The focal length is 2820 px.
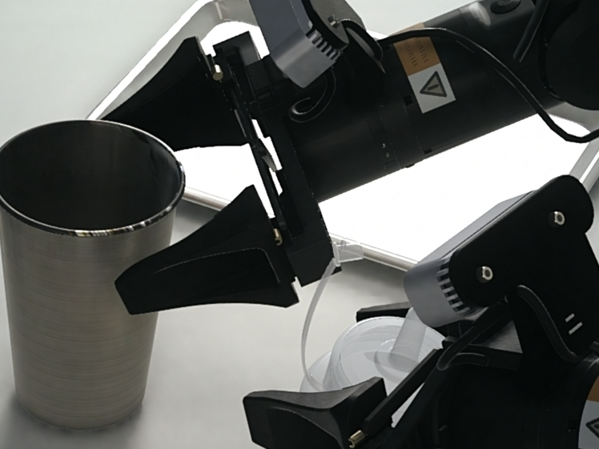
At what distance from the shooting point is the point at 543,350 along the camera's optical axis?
99.7 cm

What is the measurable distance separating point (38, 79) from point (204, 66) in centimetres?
25.9

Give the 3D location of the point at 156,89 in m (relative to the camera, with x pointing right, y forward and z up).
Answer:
(-0.065, 1.291, 0.062)

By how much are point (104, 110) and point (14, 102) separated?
0.178ft

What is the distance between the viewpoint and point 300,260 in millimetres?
1191

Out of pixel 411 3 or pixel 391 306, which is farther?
pixel 411 3

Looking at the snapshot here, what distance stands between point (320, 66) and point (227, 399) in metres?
0.210

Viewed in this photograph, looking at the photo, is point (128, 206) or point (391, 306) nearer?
point (391, 306)

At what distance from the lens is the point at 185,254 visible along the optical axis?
1.201 meters

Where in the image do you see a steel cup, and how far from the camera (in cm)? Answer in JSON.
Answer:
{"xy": [67, 224], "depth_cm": 130.4}

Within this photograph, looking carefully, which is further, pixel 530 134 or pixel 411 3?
pixel 411 3

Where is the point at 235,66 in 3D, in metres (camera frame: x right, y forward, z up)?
(-0.030, 1.310, 0.073)

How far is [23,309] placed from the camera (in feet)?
4.124

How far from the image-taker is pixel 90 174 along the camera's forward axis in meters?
1.292

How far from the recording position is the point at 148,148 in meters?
1.274

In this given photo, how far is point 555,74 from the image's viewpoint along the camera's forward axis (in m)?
1.228

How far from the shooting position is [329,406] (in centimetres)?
103.6

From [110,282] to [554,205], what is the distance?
0.927 feet
